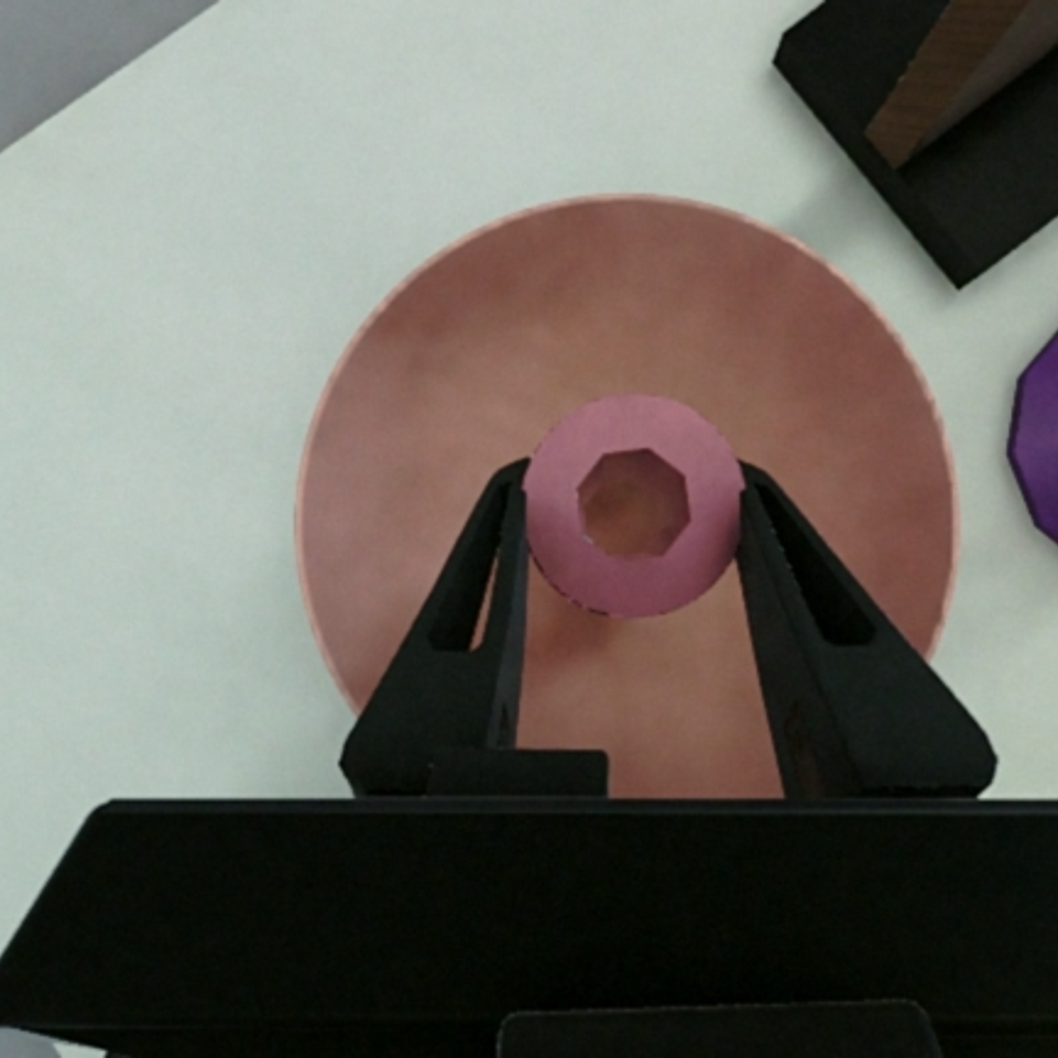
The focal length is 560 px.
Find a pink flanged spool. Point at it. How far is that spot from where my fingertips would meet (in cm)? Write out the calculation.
Where the fingertips would meet: at (629, 480), depth ~ 12.2 cm
Pink flanged spool: at (593, 449), depth ~ 11.0 cm
Forward = object depth - fingertip depth = 11.0 - 12.2 = -1.2 cm
Right of the fingertips ~ -0.8 cm
Down from the fingertips ~ -0.5 cm
Straight-line distance = sqrt(forward**2 + right**2 + down**2) = sqrt((-1.2)**2 + (-0.8)**2 + (-0.5)**2) = 1.5 cm
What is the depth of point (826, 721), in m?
0.068
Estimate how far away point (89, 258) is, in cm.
20.3
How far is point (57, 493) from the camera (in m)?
0.200
